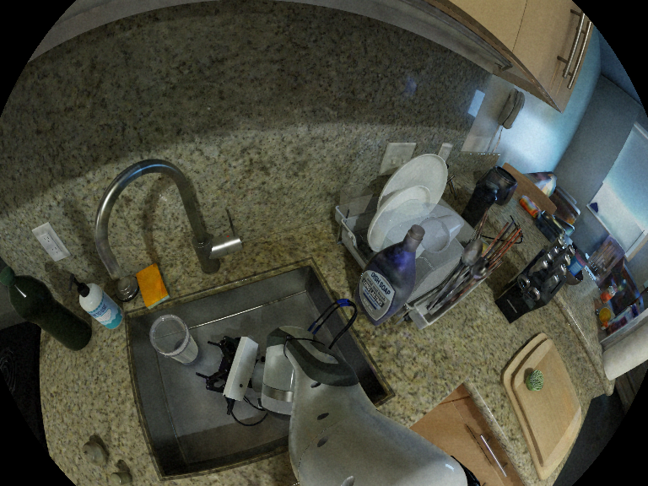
Input: What distance is the clear container near column 168, row 335 from the camera at?
A. 0.500 m
B. 1.108 m
C. 0.335 m
D. 0.744 m
Output: A
Input: How far is the wall cupboard door near column 519, row 55 to the clear container near column 168, row 335?
A. 0.910 m
B. 2.001 m
Output: A
Input: Does the camera see the spot at pixel column 472, row 200 at a greater distance than the wooden cutting board near column 512, row 402?
A. No
B. Yes
Output: B
Input: Please report the distance between the lens and the dark blue soap bottle near column 399, row 277.
A. 0.404 m
B. 0.224 m
Output: A
Input: Distance, the faucet spout near column 108, row 195 to the wooden cutting board near column 512, row 402?
A. 1.420 m
B. 2.135 m
C. 0.944 m
D. 3.210 m
Output: C
Input: How far is the wall cupboard door near column 519, row 55 from me, looking through this camera?
A. 0.389 m
B. 0.182 m
Output: B
Input: Say the depth of the faucet spout near column 108, row 195.
A. 0.103 m
B. 0.231 m
C. 0.345 m
D. 0.155 m
Output: B
